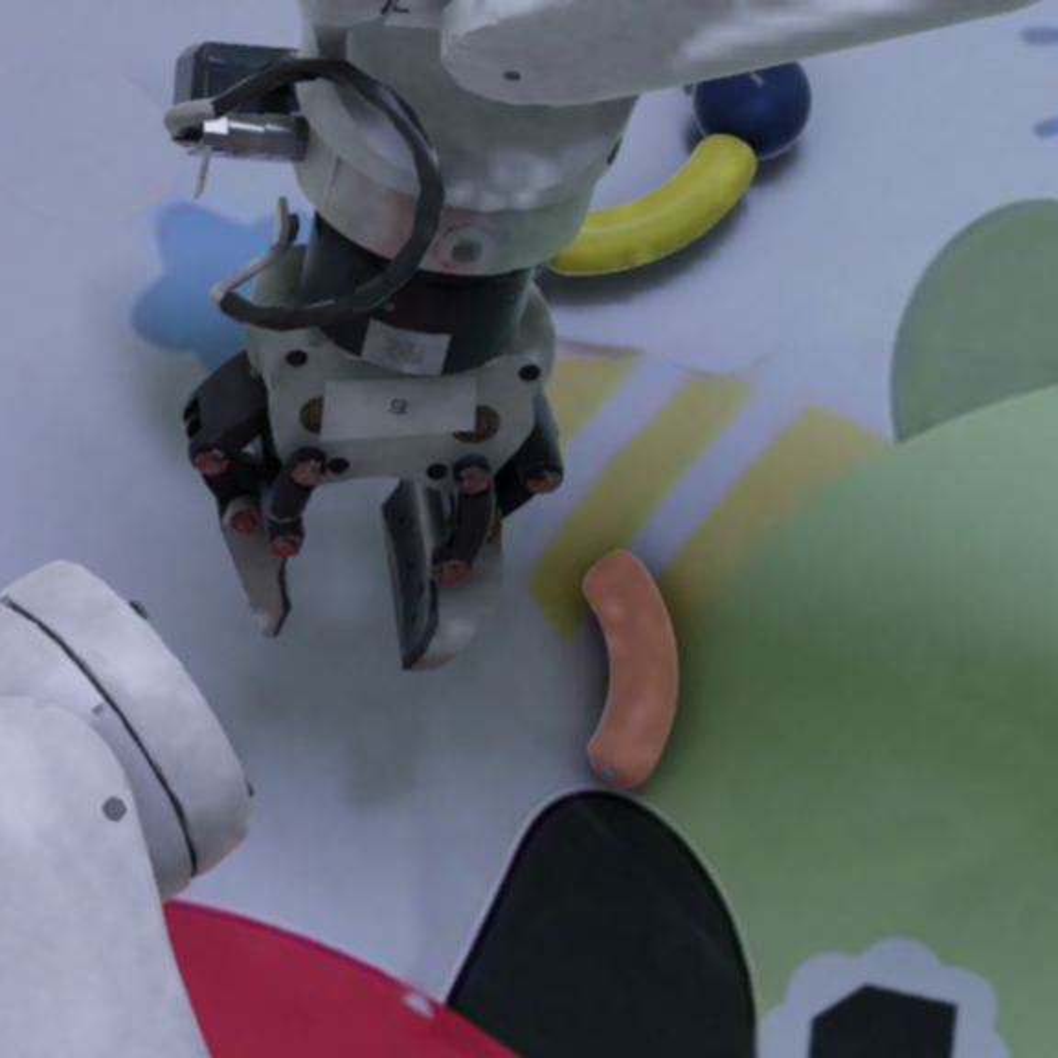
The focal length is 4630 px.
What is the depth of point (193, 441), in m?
1.189
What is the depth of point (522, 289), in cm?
114.9
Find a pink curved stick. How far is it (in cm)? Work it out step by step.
Location: (645, 621)
Edge pixels: (627, 551), (635, 785)
Size in pixels = sqrt((635 - 627)^2 + (785 - 551)^2) = 234 px
True size ≈ 6.9 cm
Depth = focal length * true size / size in pixels = 4630 * 6.9 / 234 = 136.5 cm
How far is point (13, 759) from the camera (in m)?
0.955
